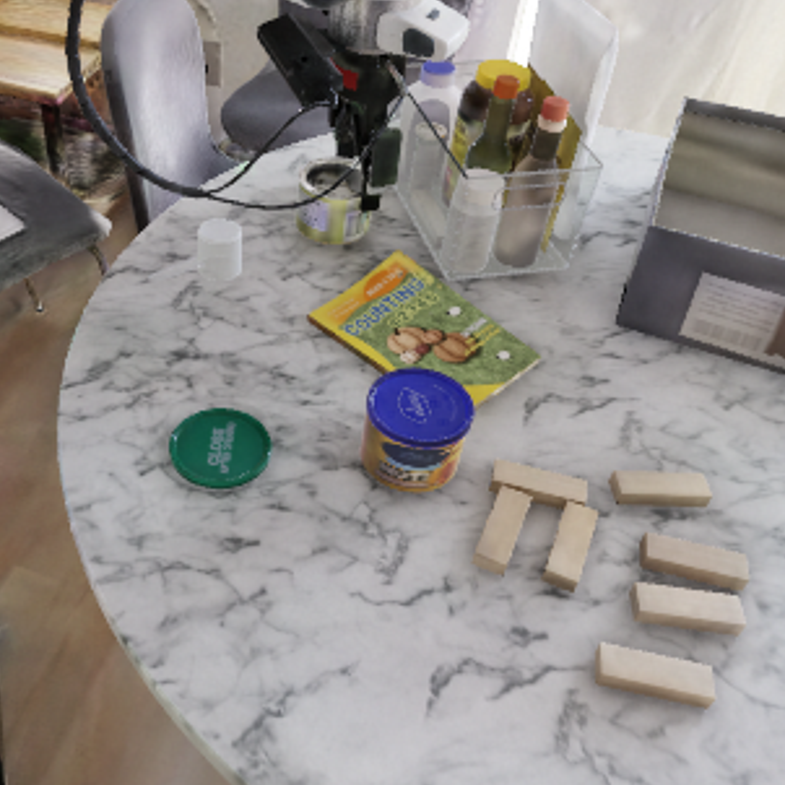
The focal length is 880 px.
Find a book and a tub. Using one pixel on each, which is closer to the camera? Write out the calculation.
Book: pixel (380, 321), depth ≈ 86.8 cm
Tub: pixel (386, 466), depth ≈ 71.3 cm
Compare the depths: 71.3 < 86.8
Answer: tub
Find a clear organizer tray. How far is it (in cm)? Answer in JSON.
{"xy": [445, 224], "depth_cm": 91.5}
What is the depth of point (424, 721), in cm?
58.7
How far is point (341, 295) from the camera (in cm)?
89.3
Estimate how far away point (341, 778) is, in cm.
55.7
